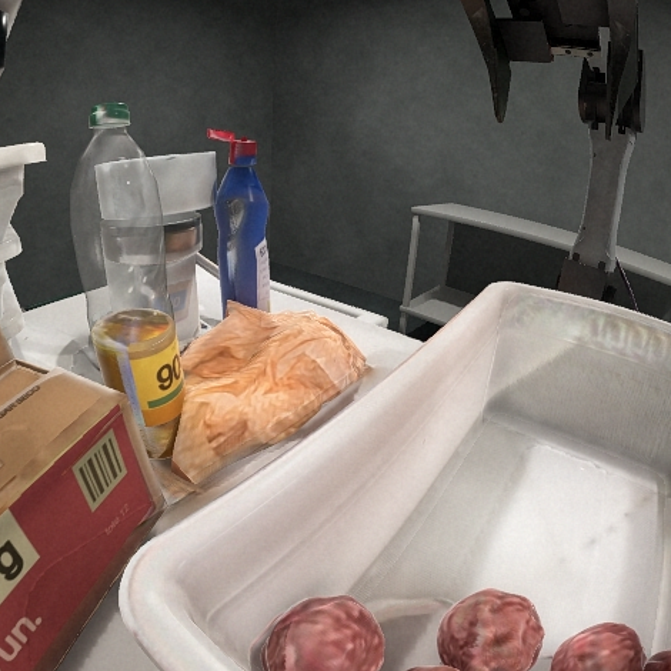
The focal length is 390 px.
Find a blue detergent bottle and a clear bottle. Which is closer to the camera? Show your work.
Blue detergent bottle: at (243, 209), depth ≈ 43.7 cm
Clear bottle: at (132, 281), depth ≈ 25.6 cm
Comparison: 25.6 < 43.7
Answer: clear bottle
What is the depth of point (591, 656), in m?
0.113
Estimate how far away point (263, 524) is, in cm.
14.2
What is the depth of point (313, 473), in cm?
16.1
